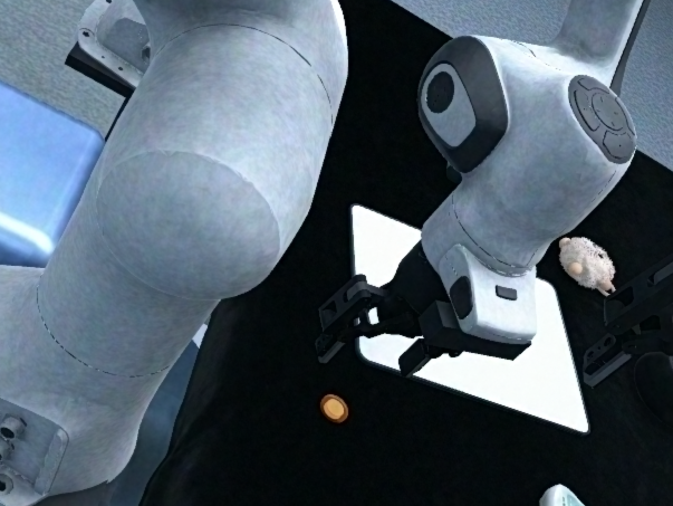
Depth-wise, the plush toy at [585, 263] or point [51, 362]: which comes first?
Answer: point [51, 362]
How far does point [106, 69] lie from the point of view of this shot?
Answer: approximately 106.2 cm
From the camera, how far is point [324, 75]?
Answer: approximately 55.0 cm
How far away from the viewer does point [431, 136] sit?
Answer: approximately 79.2 cm
Checking: how far is point [220, 94] from my camera right now?
Answer: approximately 47.9 cm
200 cm — is point [334, 353] closer than that to the camera?
Answer: yep
Estimate how far from the lens point [442, 51] is.
Answer: approximately 78.7 cm
